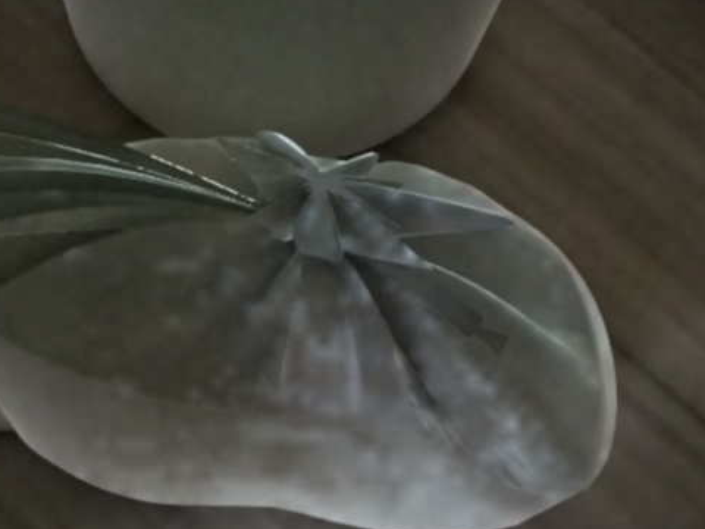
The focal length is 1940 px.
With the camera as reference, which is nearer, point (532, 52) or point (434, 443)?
point (434, 443)

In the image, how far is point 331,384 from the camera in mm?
611

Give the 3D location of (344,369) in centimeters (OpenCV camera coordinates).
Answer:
(-0.3, 3.3, 60.7)

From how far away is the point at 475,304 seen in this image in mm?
607

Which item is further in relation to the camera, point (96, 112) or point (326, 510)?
point (96, 112)

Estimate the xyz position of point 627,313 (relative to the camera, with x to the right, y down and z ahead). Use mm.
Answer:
(118, 21, 838)

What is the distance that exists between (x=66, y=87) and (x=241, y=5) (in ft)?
0.576

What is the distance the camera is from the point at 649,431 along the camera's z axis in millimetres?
816

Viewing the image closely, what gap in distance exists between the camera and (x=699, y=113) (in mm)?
885

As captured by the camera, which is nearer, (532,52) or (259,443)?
(259,443)

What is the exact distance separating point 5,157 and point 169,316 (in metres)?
0.072

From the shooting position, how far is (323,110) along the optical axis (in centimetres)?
80.2

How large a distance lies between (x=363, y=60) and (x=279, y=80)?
3.5 cm

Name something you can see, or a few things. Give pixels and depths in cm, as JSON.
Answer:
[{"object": "rubbish bag", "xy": [384, 340], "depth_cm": 59.3}]

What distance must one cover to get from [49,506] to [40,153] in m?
0.211

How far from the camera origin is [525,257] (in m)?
0.681

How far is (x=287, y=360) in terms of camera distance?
0.596 m

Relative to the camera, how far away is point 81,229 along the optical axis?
0.582 meters
